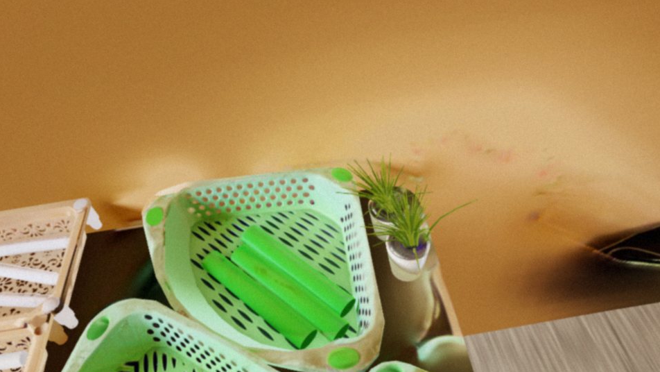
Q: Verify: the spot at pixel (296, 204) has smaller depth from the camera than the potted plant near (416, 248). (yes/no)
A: no
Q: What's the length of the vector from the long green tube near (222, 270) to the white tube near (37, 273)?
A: approximately 270 millimeters
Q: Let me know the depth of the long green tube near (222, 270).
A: approximately 647 millimeters
